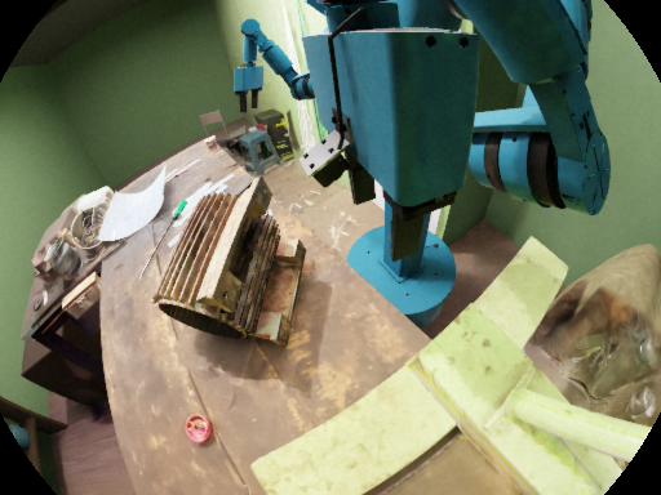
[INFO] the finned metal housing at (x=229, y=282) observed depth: 25 centimeters
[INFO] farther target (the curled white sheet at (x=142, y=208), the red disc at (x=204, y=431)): The curled white sheet
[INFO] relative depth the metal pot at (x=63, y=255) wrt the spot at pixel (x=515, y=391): 32 centimeters
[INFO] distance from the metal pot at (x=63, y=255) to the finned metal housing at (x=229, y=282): 81 centimeters
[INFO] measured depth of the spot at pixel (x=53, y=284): 55 centimeters
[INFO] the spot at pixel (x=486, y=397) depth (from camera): 20 centimeters
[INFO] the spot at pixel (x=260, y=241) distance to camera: 36 centimeters
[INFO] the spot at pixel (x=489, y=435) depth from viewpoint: 17 centimeters
